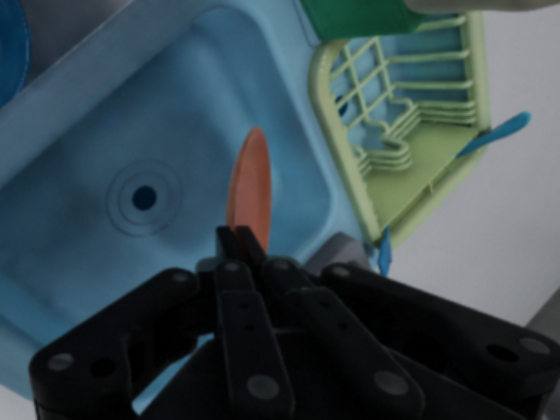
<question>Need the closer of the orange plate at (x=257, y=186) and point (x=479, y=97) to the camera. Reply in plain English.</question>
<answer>Out of the orange plate at (x=257, y=186) and point (x=479, y=97), closest to the camera is the orange plate at (x=257, y=186).</answer>
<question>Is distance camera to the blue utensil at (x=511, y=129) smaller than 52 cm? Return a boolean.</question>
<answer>True</answer>
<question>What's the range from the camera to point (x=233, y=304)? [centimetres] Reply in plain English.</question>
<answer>Point (x=233, y=304) sits 9.8 cm from the camera.</answer>
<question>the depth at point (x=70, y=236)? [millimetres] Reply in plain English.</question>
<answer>The distance from the camera to point (x=70, y=236) is 215 mm.</answer>
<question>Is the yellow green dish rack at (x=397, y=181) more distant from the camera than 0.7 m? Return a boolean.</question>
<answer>False</answer>
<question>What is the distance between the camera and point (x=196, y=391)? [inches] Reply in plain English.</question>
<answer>Along the camera's viewing axis, point (x=196, y=391) is 3.0 in out.</answer>
